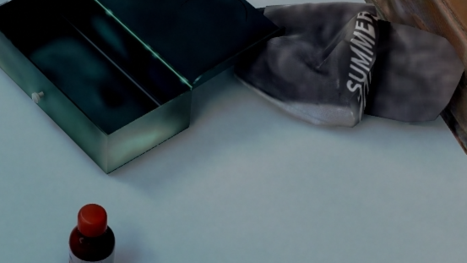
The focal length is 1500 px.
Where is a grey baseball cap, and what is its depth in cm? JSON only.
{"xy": [350, 79], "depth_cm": 166.4}
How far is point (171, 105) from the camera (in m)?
1.655
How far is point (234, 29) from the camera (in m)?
1.724
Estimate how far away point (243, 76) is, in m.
1.750
